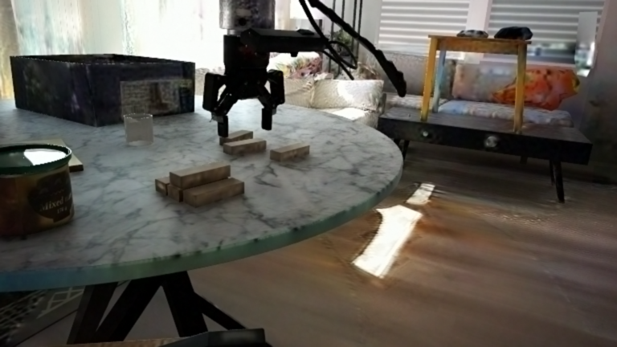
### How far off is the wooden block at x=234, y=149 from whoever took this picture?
Approximately 0.733 m

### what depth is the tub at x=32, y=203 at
Approximately 0.425 m

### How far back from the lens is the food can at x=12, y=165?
Approximately 0.423 m

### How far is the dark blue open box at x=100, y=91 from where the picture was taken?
Approximately 0.867 m

